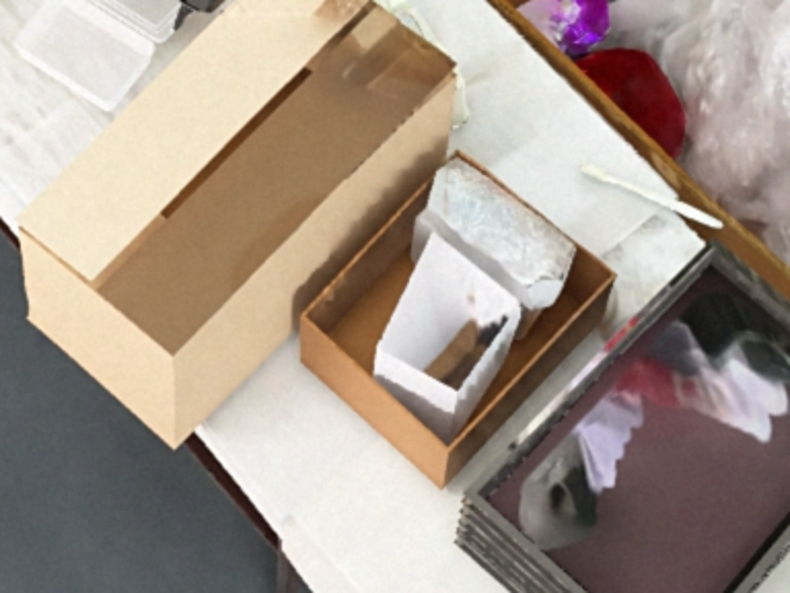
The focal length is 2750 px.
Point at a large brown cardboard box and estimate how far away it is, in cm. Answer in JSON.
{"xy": [260, 151], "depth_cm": 308.2}
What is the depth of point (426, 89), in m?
3.11
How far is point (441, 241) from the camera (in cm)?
314.0
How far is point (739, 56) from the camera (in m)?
3.61
